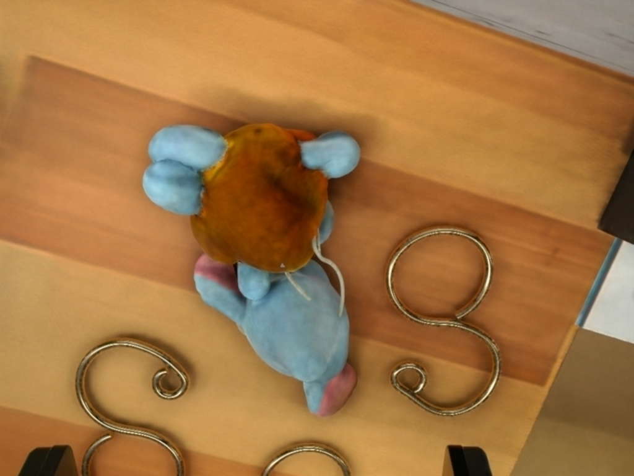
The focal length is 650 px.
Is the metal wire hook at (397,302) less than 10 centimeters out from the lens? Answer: Nope.
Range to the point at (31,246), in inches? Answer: 8.4 inches.
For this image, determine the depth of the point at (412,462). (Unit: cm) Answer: 24.6 centimeters.
